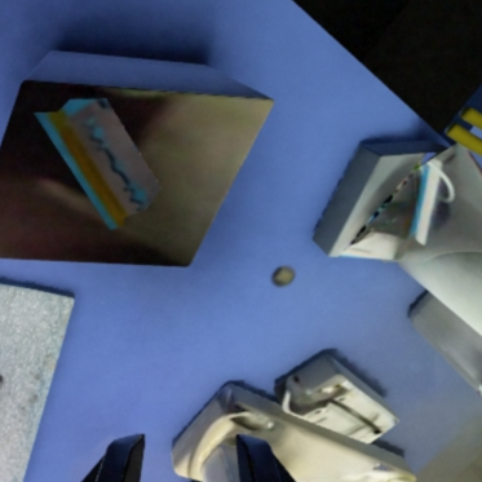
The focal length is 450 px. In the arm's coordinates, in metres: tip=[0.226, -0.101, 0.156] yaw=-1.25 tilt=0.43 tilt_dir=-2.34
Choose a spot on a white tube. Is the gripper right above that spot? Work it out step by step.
White tube: at (461, 265)
Where the gripper would land: (150, 264)
Offset right in the image ≈ 0.185 m
Offset up in the image ≈ 0.009 m
Image right, in the arm's axes = (cos(yaw), sin(yaw)) = (cos(-1.25), sin(-1.25)) = (0.315, -0.949)
Image up, in the arm's axes = (-sin(yaw), cos(yaw)) = (0.949, 0.315)
Move = offset right × image right + offset up × image up = 0.185 × (0.315, -0.949) + 0.009 × (0.949, 0.315) = (0.067, -0.173) m
New position = tip + move = (0.226, -0.101) + (0.067, -0.173) = (0.293, -0.274) m
Length of the move = √(0.067² + (-0.173)²) = 0.186 m
Lined up (within 0.02 m)? 0.186 ≥ 0.02, so no
